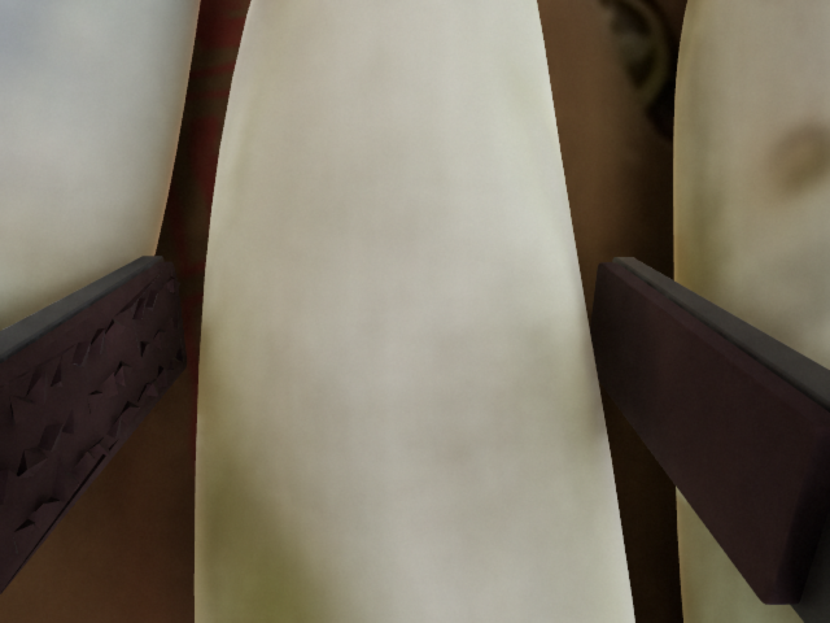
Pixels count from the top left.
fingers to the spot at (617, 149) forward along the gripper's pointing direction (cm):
5.8
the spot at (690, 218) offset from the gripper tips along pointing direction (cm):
1.3
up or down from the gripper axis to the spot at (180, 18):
up
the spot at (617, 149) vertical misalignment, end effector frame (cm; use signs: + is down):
-2.4
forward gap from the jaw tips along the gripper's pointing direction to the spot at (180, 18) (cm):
3.6
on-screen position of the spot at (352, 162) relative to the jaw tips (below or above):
above
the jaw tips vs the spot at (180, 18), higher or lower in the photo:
lower
